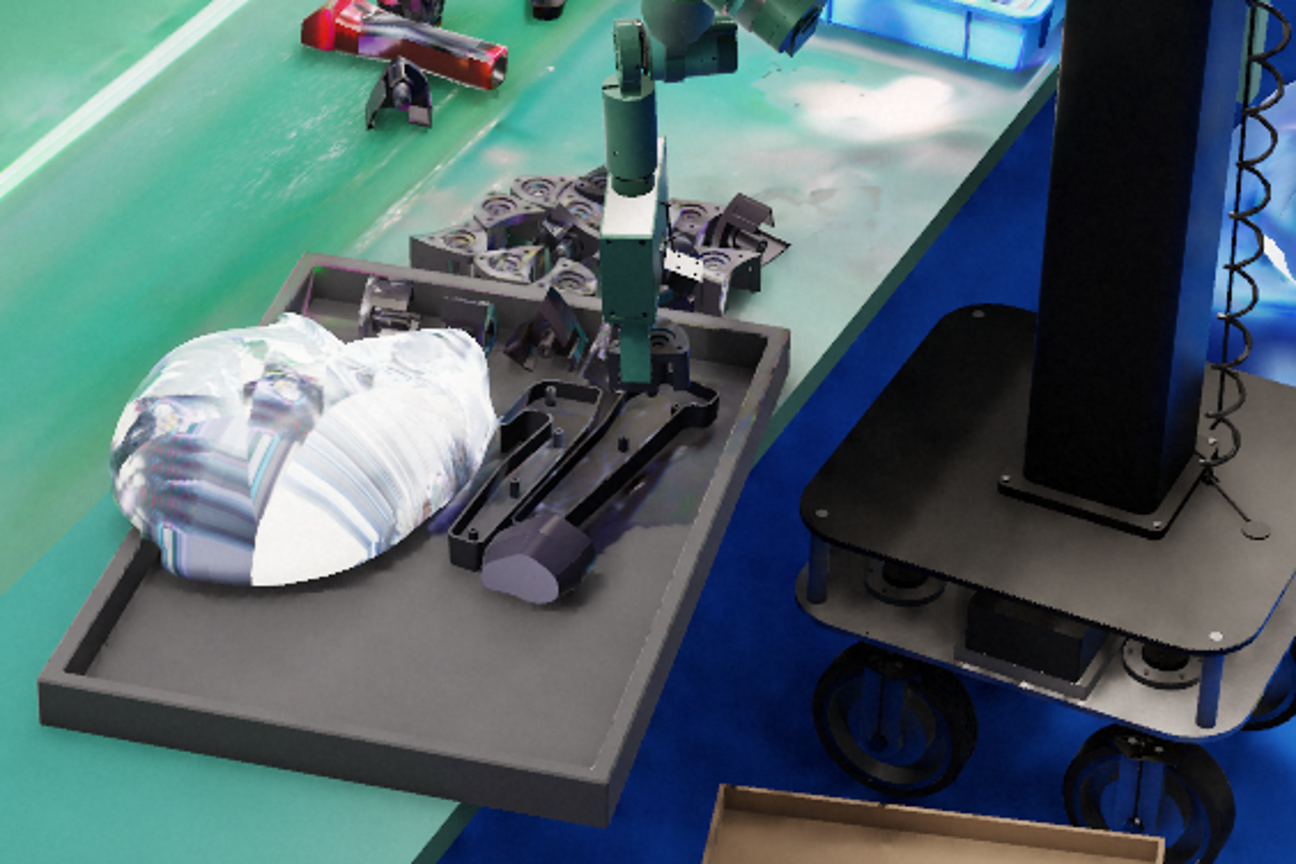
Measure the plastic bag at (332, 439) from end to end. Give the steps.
Real size ≈ 33.2 cm
Edge pixels: (110, 478), (493, 412)
Size in pixels = sqrt((493 - 110)^2 + (478 - 412)^2) = 389 px
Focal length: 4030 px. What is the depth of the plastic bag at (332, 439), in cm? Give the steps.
Distance = focal length * real size / size in pixels = 4030 * 33.2 / 389 = 343.9 cm
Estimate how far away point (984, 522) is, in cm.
395.3
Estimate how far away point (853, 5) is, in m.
4.106
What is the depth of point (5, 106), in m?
3.930
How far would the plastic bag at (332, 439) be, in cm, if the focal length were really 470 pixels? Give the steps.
Distance = focal length * real size / size in pixels = 470 * 33.2 / 389 = 40.1 cm
